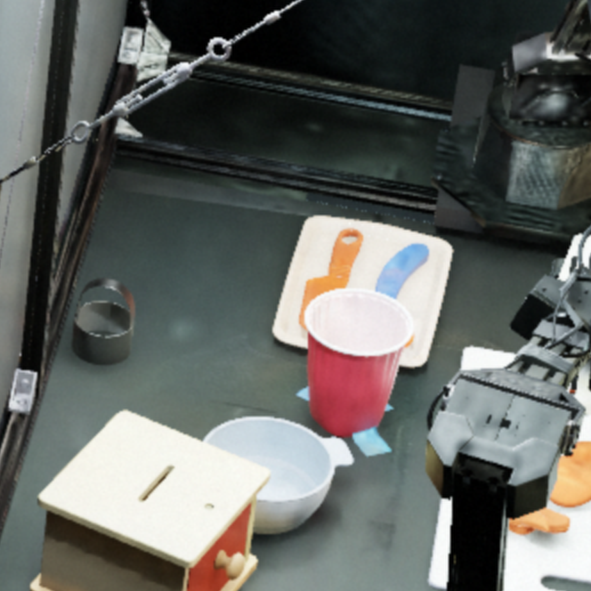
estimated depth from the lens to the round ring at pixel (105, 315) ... 3.63 m
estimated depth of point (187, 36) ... 4.01 m
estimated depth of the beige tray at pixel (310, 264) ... 3.76 m
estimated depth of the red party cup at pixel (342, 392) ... 3.51 m
